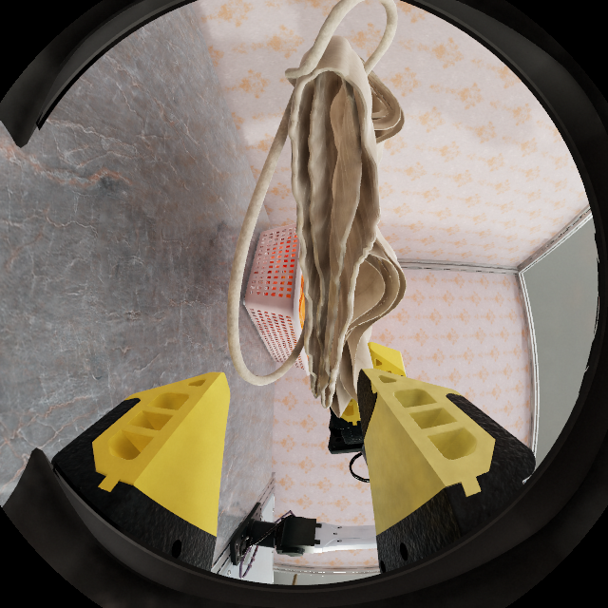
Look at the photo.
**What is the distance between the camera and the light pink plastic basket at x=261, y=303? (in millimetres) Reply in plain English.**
The depth of the light pink plastic basket at x=261, y=303 is 430 millimetres.

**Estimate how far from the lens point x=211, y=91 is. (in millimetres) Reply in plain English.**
From where the picture was taken, point x=211, y=91 is about 242 millimetres away.

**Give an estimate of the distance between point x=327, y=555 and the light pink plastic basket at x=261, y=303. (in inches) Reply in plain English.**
The distance separating point x=327, y=555 and the light pink plastic basket at x=261, y=303 is roughly 35.7 inches.

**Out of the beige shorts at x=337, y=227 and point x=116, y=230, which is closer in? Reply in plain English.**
Between the beige shorts at x=337, y=227 and point x=116, y=230, the one that comes first in depth is the beige shorts at x=337, y=227.

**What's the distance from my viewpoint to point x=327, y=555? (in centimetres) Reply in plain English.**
Relative to the camera, point x=327, y=555 sits at a depth of 56.5 centimetres.

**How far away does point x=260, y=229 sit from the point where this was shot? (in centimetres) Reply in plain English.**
Looking through the camera, point x=260, y=229 is about 54.2 centimetres away.

